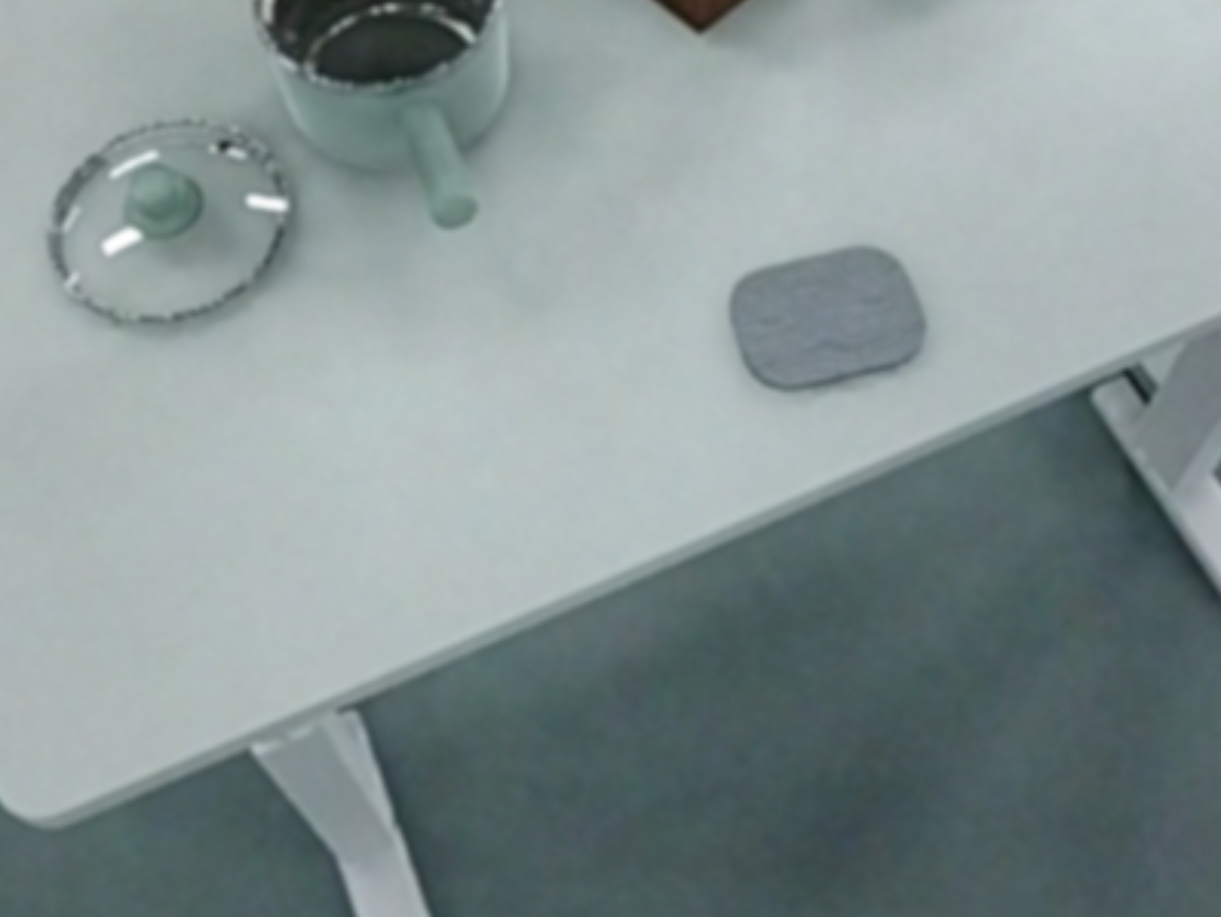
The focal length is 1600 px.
Does the clear glass pot lid at (142, 210) measure less than 8 cm from side to side?
Nope
how wide the grey rounded plate at (860, 335) is? Give it in centimetres. Answer in a sentence.
In reality, the grey rounded plate at (860, 335) is 11.7 cm wide.
How far is the green pot at (394, 44) from me, looking through this camera? Give it in centimetres. Answer in a sentence.
The camera sees the green pot at (394, 44) at a depth of 110.7 cm.
How long would a straight line from the green pot at (394, 44) to the grey rounded plate at (860, 335) be? Give it in centimetres. Answer in a sentence.
distance from the green pot at (394, 44) to the grey rounded plate at (860, 335) is roughly 38.4 cm
What depth does the camera see the clear glass pot lid at (142, 210) at? Give it in centimetres. Answer in a sentence.
The clear glass pot lid at (142, 210) lies at roughly 99.8 cm from the camera.
